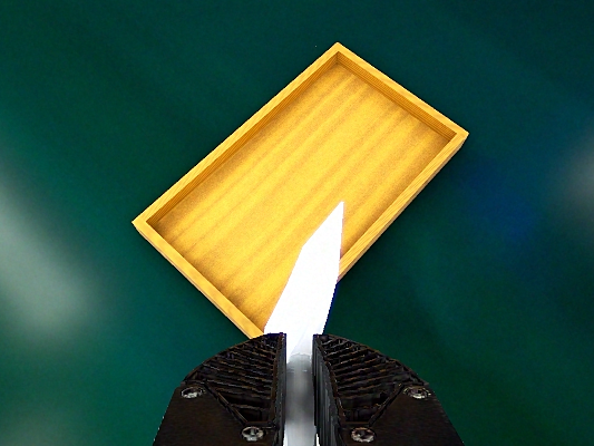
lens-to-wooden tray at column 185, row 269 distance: 40.3 centimeters
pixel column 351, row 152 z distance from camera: 47.1 centimeters
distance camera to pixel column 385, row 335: 41.1 centimeters
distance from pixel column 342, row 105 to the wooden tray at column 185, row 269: 22.4 centimeters
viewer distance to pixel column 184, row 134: 48.4 centimeters
